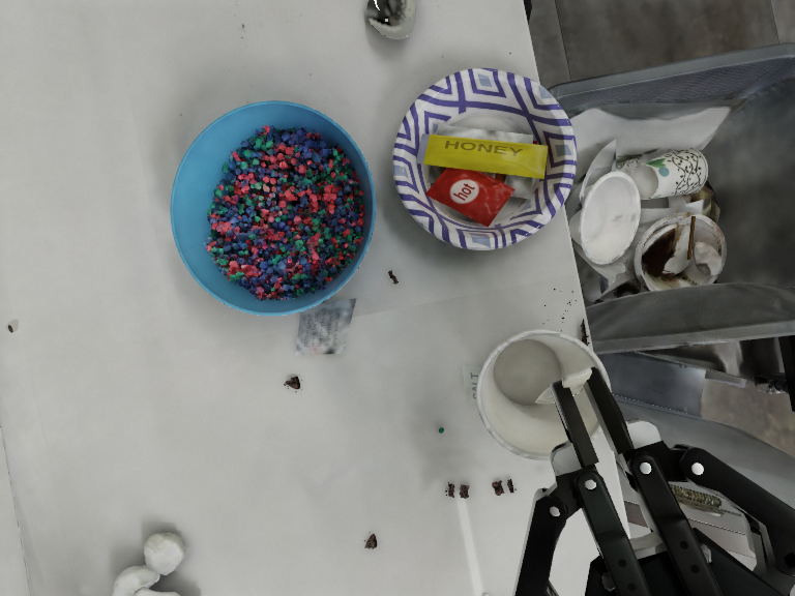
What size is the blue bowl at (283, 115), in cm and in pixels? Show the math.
Real span: about 17.7 cm
Opposite edges: (198, 283), (348, 133)
Span in the image = sqrt((348 - 198)^2 + (283 - 133)^2) = 212 px
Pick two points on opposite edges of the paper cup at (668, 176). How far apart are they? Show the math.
Real span: about 7.1 cm
Opposite edges: (666, 154), (671, 195)
Span in the image = sqrt((671 - 666)^2 + (195 - 154)^2) = 41 px
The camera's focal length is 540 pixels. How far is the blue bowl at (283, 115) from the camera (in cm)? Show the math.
Distance from the camera = focal length * real span / span in the image = 540 * 17.7 / 212 = 45.1 cm
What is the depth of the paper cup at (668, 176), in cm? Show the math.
Distance from the camera = focal length * real span / span in the image = 540 * 7.1 / 41 = 93.5 cm
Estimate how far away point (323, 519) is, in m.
0.501
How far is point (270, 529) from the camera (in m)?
0.508
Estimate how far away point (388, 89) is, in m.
0.490
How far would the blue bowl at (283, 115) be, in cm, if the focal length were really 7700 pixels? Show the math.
Distance from the camera = focal length * real span / span in the image = 7700 * 17.7 / 212 = 642.9 cm
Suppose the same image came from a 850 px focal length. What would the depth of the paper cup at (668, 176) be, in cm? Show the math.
Distance from the camera = focal length * real span / span in the image = 850 * 7.1 / 41 = 147.2 cm
